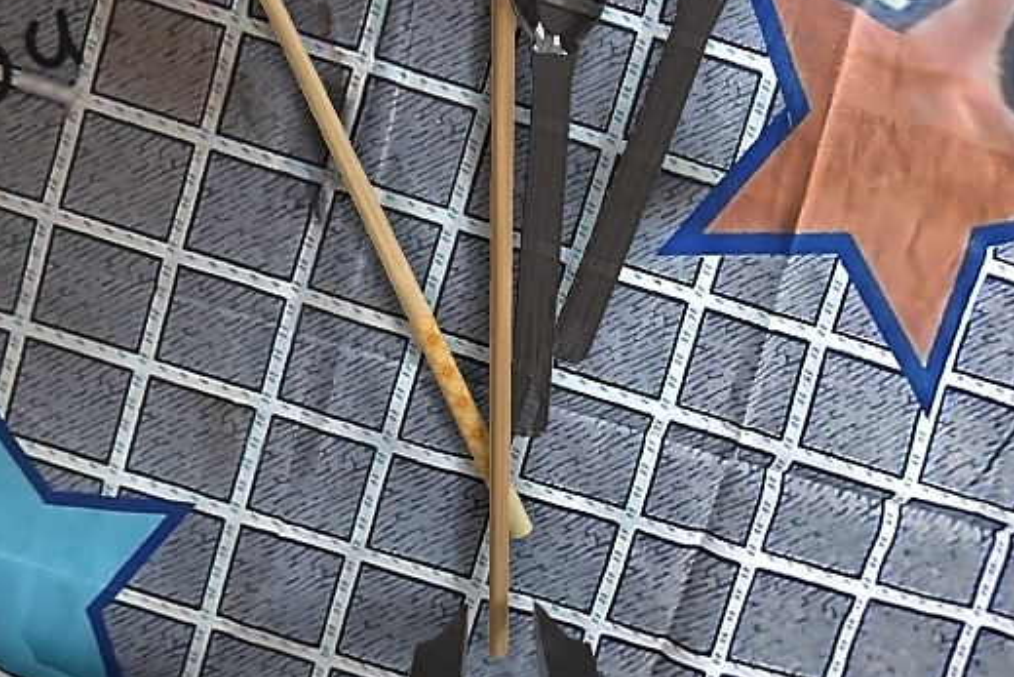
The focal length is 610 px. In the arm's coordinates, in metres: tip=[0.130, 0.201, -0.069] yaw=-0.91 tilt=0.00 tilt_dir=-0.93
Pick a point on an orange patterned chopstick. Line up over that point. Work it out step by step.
Orange patterned chopstick: pixel (334, 141)
Where the gripper would land: (500, 602)
Offset right in the picture ≈ -0.055 m
Offset up in the picture ≈ 0.151 m
Picture right, in the arm's axes = (cos(yaw), sin(yaw)) = (cos(-0.91), sin(-0.91)) = (0.614, -0.790)
Picture up, in the arm's axes = (-sin(yaw), cos(yaw)) = (0.790, 0.614)
Move = offset right × picture right + offset up × picture up = -0.055 × (0.614, -0.790) + 0.151 × (0.790, 0.614) = (0.086, 0.136) m
Target = tip + move = (0.130, 0.201) + (0.086, 0.136) = (0.216, 0.337) m
Distance to move = √(0.086² + 0.136²) = 0.161 m
Lined up before moving (within 0.02 m)? 0.161 ≥ 0.02, so no
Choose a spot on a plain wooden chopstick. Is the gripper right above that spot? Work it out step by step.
Plain wooden chopstick: pixel (498, 566)
Where the gripper would land: (500, 602)
Offset right in the picture ≈ -0.001 m
Offset up in the picture ≈ 0.012 m
Picture right, in the arm's axes = (cos(yaw), sin(yaw)) = (cos(-0.91), sin(-0.91)) = (0.614, -0.790)
Picture up, in the arm's axes = (-sin(yaw), cos(yaw)) = (0.790, 0.614)
Move = offset right × picture right + offset up × picture up = -0.001 × (0.614, -0.790) + 0.012 × (0.790, 0.614) = (0.009, 0.008) m
Target = tip + move = (0.130, 0.201) + (0.009, 0.008) = (0.139, 0.209) m
Distance to move = √(0.009² + 0.008²) = 0.012 m
Lined up (within 0.02 m)? 0.012 < 0.02, so yes
